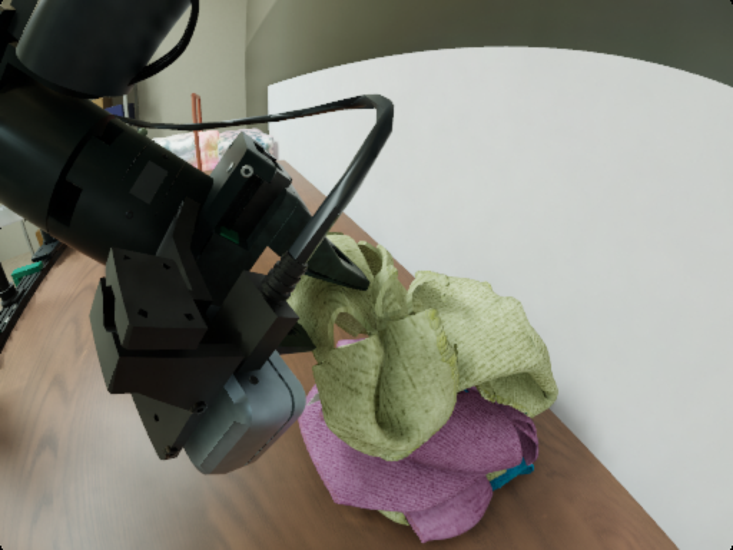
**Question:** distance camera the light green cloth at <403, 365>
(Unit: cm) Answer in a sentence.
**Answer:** The estimated depth of the light green cloth at <403, 365> from the camera is 15 cm.

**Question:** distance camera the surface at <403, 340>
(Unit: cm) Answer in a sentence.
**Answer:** The estimated depth of the surface at <403, 340> from the camera is 15 cm.

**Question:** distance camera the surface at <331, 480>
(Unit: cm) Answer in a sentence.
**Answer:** The estimated depth of the surface at <331, 480> from the camera is 20 cm.

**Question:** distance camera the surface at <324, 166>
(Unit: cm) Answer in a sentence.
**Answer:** The estimated depth of the surface at <324, 166> from the camera is 80 cm.

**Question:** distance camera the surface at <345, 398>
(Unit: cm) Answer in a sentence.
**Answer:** The estimated depth of the surface at <345, 398> from the camera is 14 cm.

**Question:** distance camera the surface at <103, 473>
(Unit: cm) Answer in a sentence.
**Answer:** The estimated depth of the surface at <103, 473> from the camera is 18 cm.

